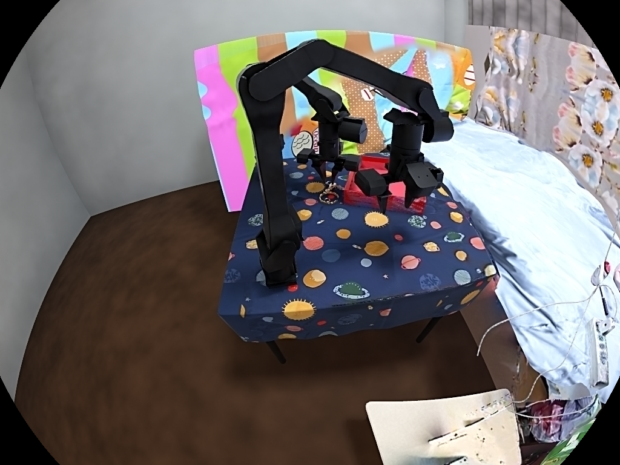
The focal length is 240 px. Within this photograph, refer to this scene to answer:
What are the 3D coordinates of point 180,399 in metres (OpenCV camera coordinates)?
(-0.536, 0.689, 0.696)

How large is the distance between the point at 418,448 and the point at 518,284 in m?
0.488

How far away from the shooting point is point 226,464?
20.14 inches

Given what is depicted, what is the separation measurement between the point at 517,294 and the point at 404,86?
0.527 meters

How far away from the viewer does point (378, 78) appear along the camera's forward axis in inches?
10.91

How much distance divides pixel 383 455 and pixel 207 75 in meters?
1.427

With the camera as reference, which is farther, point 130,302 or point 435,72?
point 130,302

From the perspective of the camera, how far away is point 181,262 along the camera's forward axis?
4.151 feet

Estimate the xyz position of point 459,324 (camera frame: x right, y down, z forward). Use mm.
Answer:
(669, 411, 854)

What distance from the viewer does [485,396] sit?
42.9 centimetres

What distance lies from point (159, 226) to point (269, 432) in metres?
1.564

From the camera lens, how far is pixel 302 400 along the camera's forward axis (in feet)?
2.340

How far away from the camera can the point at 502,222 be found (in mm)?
528

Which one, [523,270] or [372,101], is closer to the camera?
[523,270]

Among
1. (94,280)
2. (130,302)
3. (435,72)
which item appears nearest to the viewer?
(435,72)

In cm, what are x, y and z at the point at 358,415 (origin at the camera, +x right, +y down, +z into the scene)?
(17.2, 65.4, 65.1)

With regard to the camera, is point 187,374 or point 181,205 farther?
point 181,205

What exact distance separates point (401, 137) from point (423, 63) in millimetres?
986

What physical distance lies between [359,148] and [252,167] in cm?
49.8

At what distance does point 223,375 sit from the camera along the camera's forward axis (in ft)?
2.595

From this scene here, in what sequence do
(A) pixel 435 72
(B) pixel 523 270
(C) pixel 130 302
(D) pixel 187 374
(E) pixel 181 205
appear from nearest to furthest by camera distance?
(B) pixel 523 270
(D) pixel 187 374
(A) pixel 435 72
(C) pixel 130 302
(E) pixel 181 205

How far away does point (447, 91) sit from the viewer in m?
0.959

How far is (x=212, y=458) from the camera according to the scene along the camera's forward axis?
52.6 centimetres
